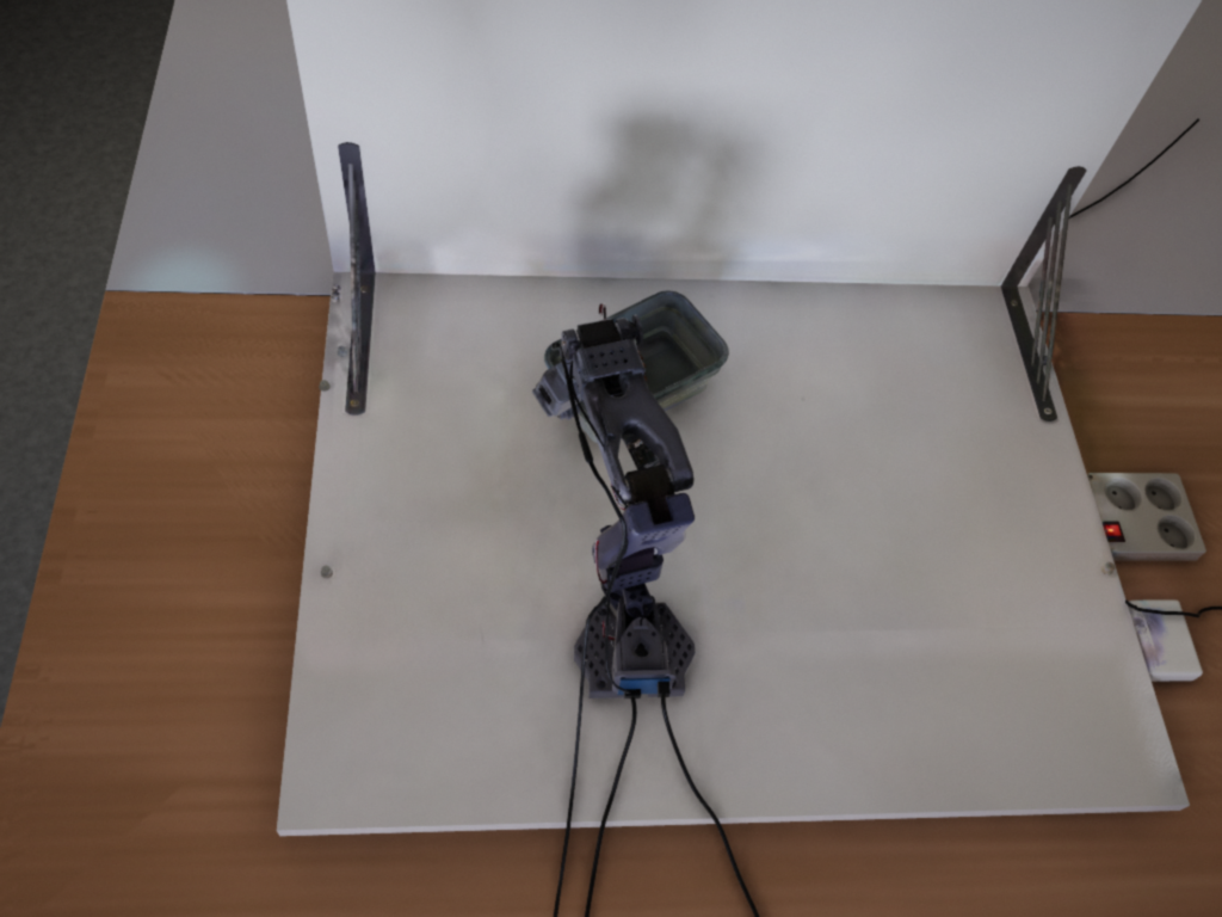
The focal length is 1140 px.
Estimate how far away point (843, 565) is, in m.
1.119
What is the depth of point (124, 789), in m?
0.964
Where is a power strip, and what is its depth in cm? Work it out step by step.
Location: (1150, 522)
Opposite edges: (1100, 517), (1194, 517)
Size in the image = 1194 − 1100 = 94 px
Actual size ≈ 10.3 cm
Distance = focal length × actual size / size in the image = 1140 × 10.3 / 94 = 124.9 cm
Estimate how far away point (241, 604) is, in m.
1.060
